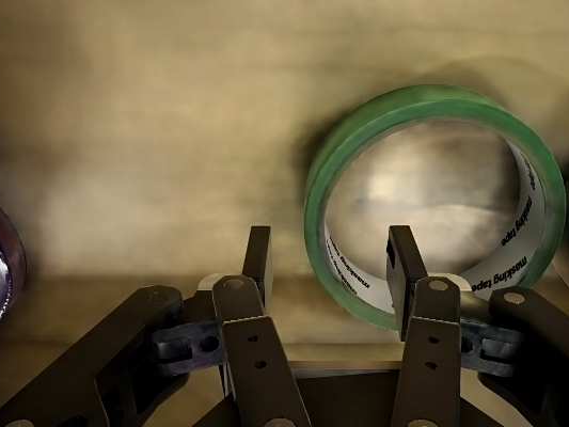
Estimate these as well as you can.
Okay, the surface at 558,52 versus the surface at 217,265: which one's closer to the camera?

The surface at 558,52, I think.

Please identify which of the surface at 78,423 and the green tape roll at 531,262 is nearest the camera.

Looks like the surface at 78,423.

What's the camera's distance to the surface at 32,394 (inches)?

Roughly 4.4 inches from the viewpoint.

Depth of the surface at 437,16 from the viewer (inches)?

Its depth is about 7.3 inches.

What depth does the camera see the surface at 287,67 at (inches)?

7.7 inches.

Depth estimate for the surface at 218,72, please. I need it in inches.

Roughly 7.7 inches from the viewpoint.

